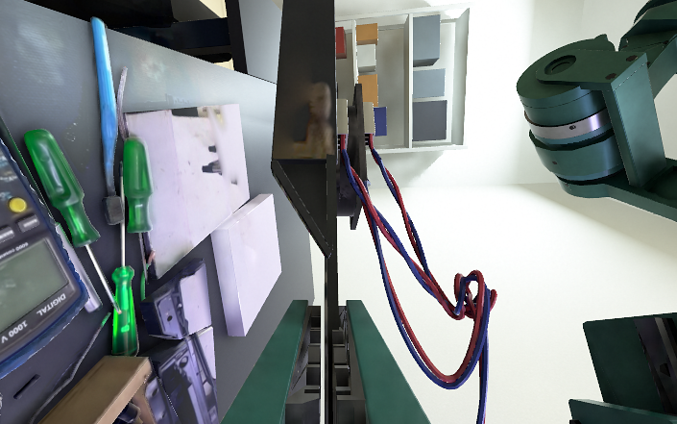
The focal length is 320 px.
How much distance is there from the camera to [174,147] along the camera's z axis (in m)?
0.378

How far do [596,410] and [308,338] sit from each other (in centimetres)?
10.3

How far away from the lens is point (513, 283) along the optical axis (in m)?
1.350

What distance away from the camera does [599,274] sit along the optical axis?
4.542 ft

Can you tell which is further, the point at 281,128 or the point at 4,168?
the point at 4,168

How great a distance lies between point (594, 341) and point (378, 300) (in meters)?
1.190

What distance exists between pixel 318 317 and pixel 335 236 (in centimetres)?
1.8

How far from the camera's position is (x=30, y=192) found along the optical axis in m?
0.185

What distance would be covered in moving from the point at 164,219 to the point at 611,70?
41.0 centimetres

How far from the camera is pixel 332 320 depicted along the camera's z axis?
0.064 meters

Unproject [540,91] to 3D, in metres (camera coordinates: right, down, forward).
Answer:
(0.151, -0.091, 0.248)

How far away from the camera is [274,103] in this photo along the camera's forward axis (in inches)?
32.12

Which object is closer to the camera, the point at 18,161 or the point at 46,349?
the point at 18,161

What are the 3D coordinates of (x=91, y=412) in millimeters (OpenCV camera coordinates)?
(-179, 145, 229)

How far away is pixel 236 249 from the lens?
49.9 centimetres

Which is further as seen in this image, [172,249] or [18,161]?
[172,249]

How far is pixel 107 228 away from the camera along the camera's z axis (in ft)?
0.945
